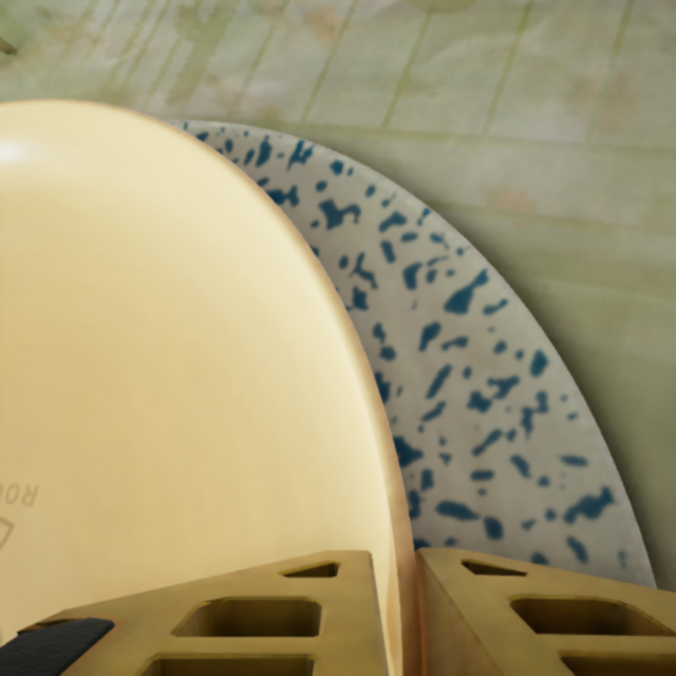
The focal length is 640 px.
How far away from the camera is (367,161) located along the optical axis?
0.153 metres

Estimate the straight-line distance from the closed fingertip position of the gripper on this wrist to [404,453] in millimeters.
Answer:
40

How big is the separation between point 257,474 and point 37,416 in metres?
0.052

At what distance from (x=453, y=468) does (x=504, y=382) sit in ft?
0.056

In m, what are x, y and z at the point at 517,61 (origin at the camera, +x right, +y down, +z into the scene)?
(0.041, -0.064, 0.148)

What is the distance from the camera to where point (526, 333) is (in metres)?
0.108

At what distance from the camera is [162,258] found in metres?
0.127

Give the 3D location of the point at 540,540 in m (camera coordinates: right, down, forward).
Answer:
(0.031, 0.031, 0.099)

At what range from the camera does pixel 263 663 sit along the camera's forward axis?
41 mm

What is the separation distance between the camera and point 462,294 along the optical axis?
117mm

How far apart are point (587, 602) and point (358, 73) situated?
0.143 m

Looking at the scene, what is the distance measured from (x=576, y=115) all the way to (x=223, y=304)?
0.279ft

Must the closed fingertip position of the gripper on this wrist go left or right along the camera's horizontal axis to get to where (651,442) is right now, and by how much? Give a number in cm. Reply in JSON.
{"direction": "right", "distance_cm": 4.6}

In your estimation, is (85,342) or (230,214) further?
(85,342)

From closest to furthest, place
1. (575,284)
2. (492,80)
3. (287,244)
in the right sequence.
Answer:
1. (287,244)
2. (575,284)
3. (492,80)

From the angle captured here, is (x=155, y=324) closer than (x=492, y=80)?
Yes

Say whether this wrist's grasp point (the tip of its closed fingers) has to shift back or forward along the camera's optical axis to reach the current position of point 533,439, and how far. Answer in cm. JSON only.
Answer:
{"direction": "forward", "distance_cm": 2.6}

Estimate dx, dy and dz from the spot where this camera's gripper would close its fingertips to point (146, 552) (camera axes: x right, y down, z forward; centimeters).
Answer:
(-3.9, 0.6, 3.1)

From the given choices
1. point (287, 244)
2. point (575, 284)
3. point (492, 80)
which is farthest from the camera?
point (492, 80)

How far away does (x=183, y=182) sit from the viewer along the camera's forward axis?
116 millimetres

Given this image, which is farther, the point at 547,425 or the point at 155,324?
the point at 155,324

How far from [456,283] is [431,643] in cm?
6.9

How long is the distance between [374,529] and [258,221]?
1.95 inches

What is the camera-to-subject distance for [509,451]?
0.348ft

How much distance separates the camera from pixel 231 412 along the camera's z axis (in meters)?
0.112

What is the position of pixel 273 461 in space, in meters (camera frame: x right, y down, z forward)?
(-0.011, 0.020, 0.105)

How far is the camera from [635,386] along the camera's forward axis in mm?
112
